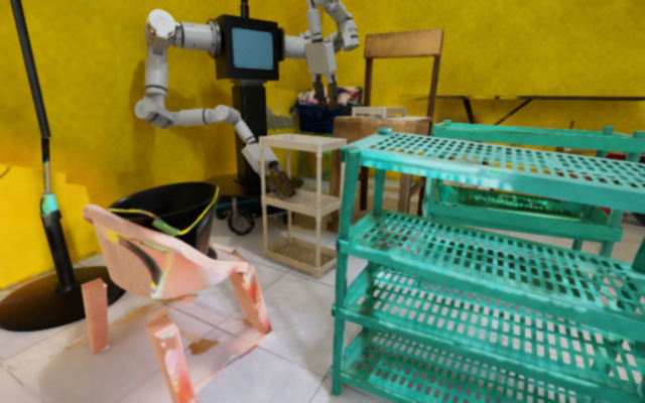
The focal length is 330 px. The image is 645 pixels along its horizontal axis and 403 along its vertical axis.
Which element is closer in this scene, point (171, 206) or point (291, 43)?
point (171, 206)

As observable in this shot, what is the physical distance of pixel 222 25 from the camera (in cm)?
157.4

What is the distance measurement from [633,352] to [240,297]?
0.926 m

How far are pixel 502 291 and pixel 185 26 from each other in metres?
1.612

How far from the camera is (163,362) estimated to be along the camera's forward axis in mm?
741

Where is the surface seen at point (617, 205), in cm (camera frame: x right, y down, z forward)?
(40.2, 0.5, 45.5)

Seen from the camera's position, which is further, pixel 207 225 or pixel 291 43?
pixel 291 43

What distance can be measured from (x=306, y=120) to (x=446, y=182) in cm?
120.0

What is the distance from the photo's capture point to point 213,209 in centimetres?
89.4

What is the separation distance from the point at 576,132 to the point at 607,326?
102.0cm

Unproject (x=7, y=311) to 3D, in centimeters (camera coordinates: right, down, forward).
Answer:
(-105.0, 36.8, 111.1)

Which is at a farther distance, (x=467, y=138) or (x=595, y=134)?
(x=595, y=134)

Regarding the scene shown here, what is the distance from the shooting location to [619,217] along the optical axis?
39.57 inches

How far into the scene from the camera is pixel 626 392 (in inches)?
20.40

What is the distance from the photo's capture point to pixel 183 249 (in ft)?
2.437

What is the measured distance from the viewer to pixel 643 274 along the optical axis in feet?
1.952

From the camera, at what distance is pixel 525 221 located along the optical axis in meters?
1.114
